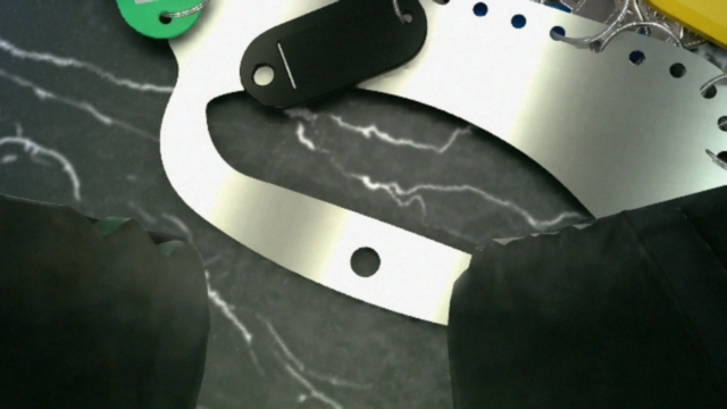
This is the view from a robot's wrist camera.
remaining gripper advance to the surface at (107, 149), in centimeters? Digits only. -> 10.7
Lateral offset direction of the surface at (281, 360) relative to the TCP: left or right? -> left
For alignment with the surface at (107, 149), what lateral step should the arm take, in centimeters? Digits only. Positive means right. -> -6.2
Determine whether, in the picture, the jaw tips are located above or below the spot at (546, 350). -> Above.
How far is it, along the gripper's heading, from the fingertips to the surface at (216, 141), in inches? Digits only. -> 4.2
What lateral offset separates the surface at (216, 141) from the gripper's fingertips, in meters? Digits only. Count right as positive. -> -0.034
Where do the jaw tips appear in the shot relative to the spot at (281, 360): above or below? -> Above.
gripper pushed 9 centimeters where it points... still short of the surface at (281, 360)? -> No.
